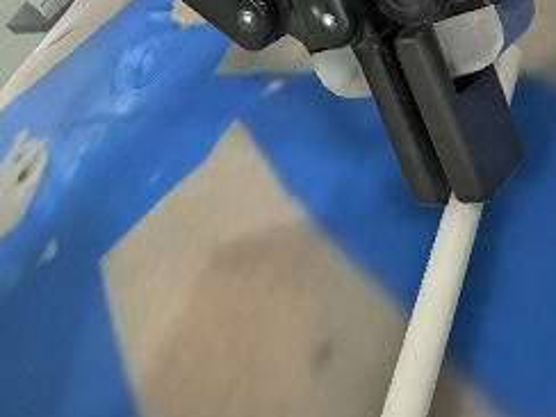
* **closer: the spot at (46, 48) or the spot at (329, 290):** The spot at (329, 290)
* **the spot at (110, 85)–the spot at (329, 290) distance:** 222 millimeters
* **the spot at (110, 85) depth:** 340 millimeters
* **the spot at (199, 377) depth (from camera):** 171 millimeters
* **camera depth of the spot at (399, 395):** 123 millimeters
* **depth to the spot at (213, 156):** 230 millimeters
